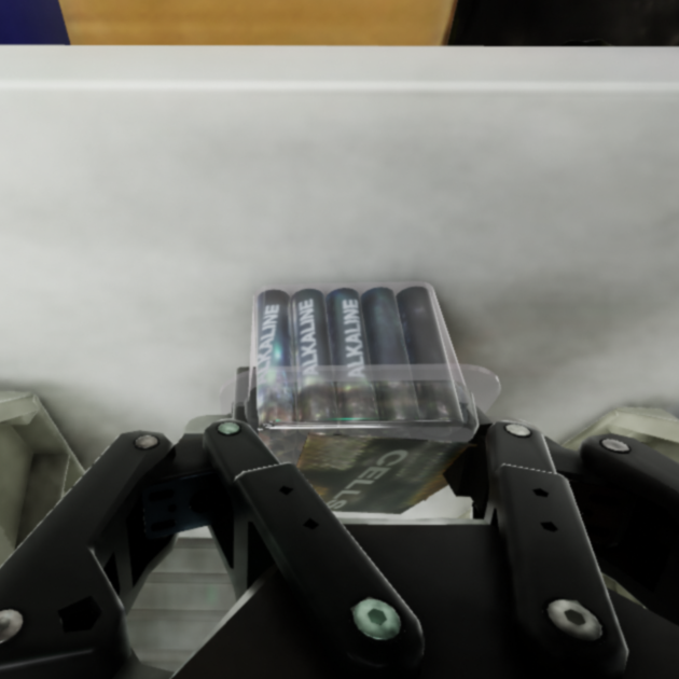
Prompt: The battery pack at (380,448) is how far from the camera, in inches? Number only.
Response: 5.1

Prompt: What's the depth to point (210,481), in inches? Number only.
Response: 4.2

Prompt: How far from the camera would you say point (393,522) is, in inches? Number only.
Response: 3.7

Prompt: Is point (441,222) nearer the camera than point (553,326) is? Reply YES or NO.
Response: YES

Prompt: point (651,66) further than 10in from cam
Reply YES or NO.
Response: NO

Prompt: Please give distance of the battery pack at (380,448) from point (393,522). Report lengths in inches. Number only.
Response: 1.4

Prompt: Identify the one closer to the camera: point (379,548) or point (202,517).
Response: point (379,548)

